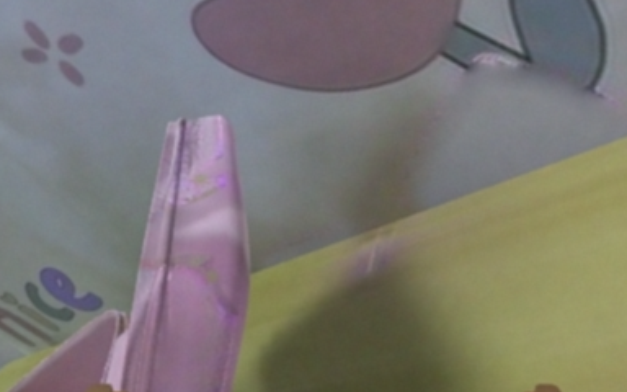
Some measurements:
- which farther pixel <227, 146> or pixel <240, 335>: pixel <227, 146>
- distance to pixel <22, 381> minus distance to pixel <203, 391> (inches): 8.1
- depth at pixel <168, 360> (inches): 7.3
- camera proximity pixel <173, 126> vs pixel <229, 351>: pixel <229, 351>
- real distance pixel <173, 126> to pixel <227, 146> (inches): 1.9
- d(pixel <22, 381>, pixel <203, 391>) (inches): 10.1
